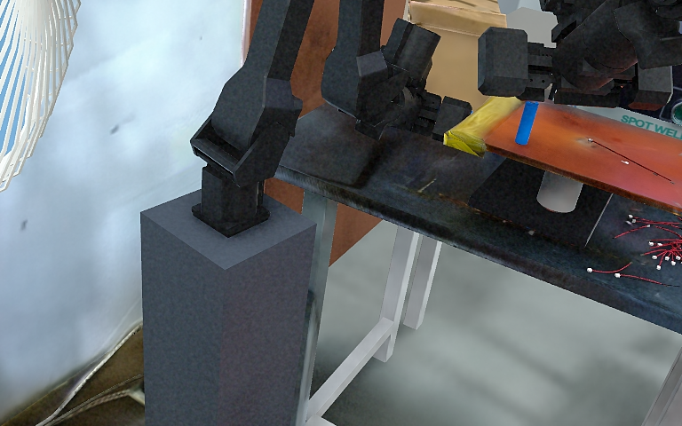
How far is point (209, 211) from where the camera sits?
2.460ft

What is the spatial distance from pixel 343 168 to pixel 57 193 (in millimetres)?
412

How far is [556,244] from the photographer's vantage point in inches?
32.28

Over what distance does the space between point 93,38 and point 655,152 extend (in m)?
0.74

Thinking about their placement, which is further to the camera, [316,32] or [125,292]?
[316,32]

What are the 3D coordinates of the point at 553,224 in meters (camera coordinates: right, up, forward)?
(0.256, -0.014, 0.831)

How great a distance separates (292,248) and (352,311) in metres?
1.08

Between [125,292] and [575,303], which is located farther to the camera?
[575,303]

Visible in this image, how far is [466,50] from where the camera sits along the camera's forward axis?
1060mm

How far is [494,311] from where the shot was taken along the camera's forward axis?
1.91m

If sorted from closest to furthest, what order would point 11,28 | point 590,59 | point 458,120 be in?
point 11,28, point 590,59, point 458,120

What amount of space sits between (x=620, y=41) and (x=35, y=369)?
3.126 ft

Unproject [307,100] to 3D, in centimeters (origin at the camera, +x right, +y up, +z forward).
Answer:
(-7.3, 24.6, 151.3)

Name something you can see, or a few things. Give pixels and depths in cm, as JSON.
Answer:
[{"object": "orange-topped stand", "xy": [553, 181], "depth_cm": 84.0}]

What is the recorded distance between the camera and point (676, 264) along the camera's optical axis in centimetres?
81.8

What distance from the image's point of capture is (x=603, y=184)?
2.388 feet

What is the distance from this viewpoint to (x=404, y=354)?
1713 millimetres

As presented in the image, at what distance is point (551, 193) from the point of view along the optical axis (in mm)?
848
